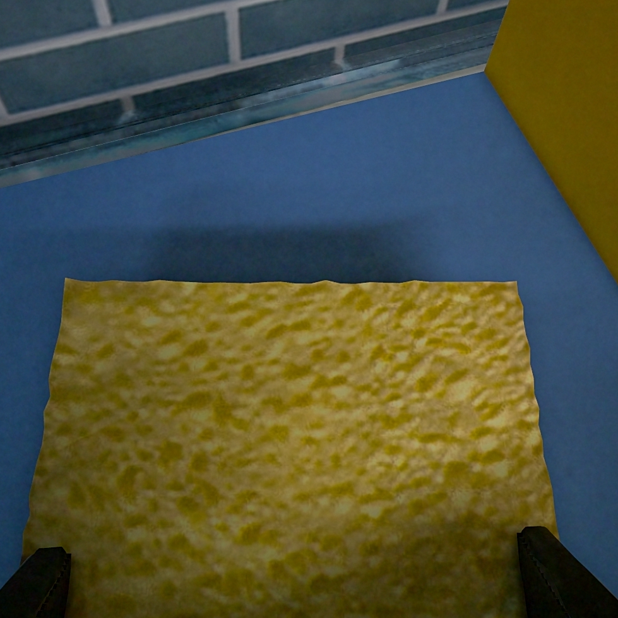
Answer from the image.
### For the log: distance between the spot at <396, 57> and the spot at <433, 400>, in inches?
roughly 13.2 inches

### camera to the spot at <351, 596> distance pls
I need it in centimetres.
roughly 9.1 centimetres

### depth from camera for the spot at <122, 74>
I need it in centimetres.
roughly 34.5 centimetres

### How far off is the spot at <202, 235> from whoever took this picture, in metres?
roughly 0.155 metres

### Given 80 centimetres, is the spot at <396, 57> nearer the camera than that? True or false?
true

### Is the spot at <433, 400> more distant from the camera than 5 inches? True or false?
false

